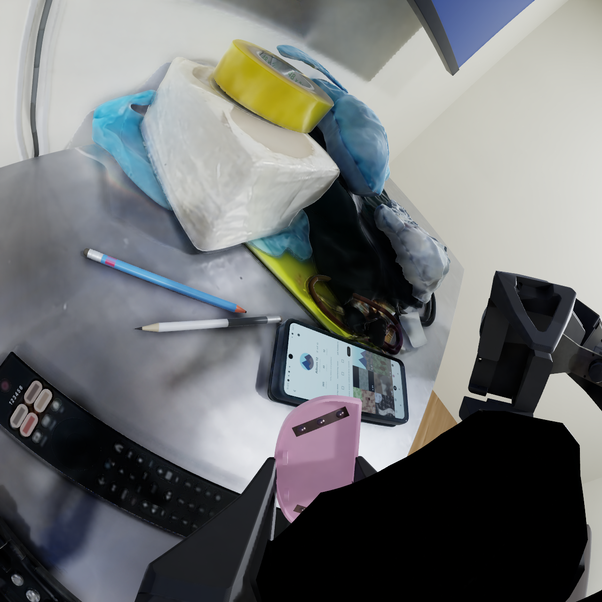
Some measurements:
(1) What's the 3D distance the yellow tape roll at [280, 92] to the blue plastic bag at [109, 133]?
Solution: 0.182 m
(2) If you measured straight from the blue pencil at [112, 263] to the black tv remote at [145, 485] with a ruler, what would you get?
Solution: 0.172 m
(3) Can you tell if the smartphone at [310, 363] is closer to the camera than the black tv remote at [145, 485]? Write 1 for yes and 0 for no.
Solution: 0
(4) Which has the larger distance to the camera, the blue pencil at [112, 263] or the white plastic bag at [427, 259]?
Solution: The white plastic bag
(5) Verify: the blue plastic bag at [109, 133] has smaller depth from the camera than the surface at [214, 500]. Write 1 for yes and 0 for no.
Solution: 0
